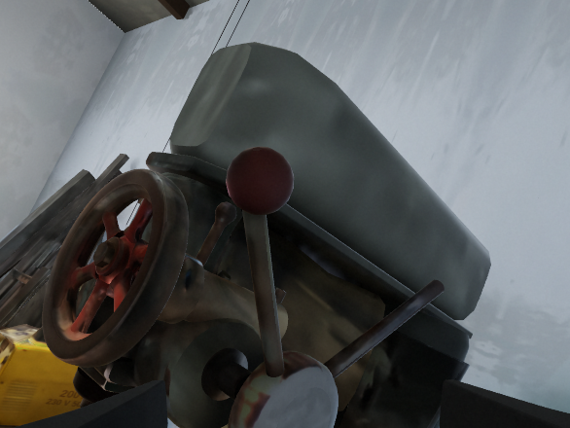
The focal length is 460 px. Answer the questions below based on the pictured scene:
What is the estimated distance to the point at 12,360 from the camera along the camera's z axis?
132.5 cm

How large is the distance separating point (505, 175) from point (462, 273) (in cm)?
47.2

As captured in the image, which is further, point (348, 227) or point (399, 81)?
point (399, 81)

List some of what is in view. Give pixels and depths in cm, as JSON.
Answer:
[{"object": "red handwheel", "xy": [142, 283], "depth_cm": 25.7}]

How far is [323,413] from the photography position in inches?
13.80

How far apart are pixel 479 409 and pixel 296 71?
377 mm

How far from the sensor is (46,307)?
322 millimetres

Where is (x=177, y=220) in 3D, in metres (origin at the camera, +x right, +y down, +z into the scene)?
(-0.066, 0.005, 0.278)

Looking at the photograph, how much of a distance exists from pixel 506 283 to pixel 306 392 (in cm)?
74.5

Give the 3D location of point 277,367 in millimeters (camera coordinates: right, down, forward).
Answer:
(-5, 110, 319)

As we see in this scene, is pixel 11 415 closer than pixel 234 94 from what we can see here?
No

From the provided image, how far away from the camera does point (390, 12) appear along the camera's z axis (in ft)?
5.184

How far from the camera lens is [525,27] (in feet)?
3.888

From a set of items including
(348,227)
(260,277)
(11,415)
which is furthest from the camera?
(11,415)

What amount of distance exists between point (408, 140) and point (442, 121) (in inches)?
3.95

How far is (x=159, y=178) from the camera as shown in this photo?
0.300 m

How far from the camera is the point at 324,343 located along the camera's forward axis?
554mm

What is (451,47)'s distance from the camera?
52.12 inches
